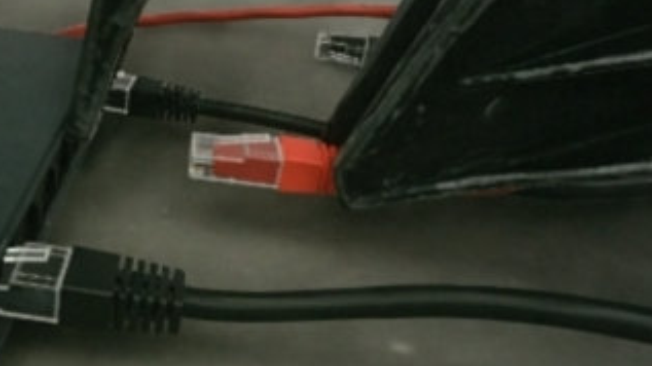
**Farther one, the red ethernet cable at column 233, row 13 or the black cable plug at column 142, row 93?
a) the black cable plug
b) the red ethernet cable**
b

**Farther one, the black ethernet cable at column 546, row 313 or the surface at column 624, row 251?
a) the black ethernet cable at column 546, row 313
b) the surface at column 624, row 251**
b

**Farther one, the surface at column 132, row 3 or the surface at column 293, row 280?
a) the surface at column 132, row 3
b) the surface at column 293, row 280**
b

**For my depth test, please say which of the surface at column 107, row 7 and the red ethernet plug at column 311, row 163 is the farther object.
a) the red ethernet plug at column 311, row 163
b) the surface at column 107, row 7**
a

